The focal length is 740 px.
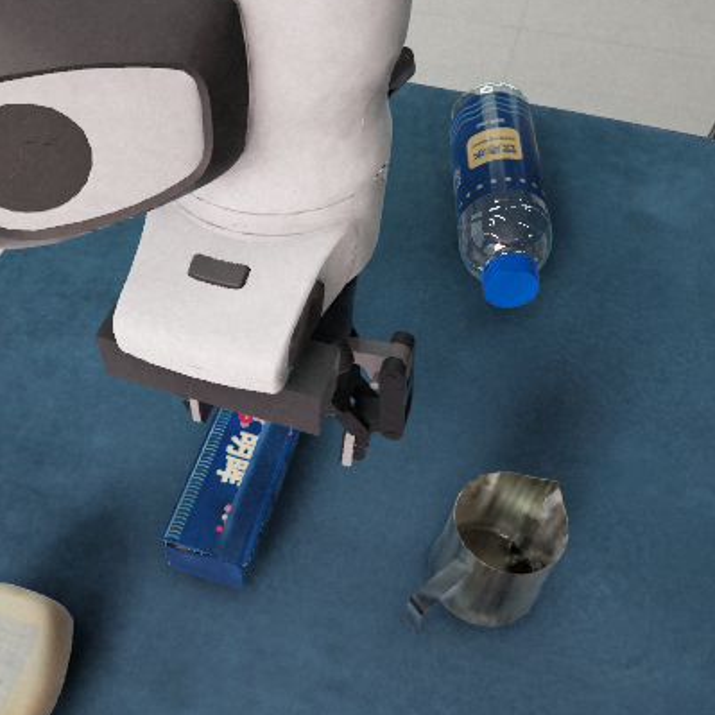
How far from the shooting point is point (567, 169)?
70.4 centimetres

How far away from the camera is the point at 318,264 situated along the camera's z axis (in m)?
0.261

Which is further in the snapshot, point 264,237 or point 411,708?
point 411,708

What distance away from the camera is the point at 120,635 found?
42.3 cm

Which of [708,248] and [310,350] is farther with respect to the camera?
[708,248]

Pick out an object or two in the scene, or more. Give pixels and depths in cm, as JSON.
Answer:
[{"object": "metal cup", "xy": [506, 516], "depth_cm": 46.0}, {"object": "drink bottle", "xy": [516, 221], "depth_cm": 55.9}]

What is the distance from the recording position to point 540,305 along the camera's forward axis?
60.2 centimetres

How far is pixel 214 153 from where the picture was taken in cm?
20.9

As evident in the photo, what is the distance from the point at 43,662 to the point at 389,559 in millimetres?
210

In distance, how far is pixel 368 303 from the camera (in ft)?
1.948

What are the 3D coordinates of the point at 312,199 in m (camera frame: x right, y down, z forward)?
(-0.016, -0.053, 0.254)

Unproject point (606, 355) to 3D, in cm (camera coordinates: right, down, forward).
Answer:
(18.3, 0.0, 57.5)

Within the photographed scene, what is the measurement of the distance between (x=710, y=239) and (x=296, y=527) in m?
0.430

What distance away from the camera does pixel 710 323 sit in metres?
0.600

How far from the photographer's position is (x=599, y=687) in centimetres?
42.6

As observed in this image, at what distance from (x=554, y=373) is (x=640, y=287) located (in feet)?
0.389

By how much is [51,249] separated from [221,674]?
0.383m

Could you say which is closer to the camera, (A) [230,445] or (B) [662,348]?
(A) [230,445]
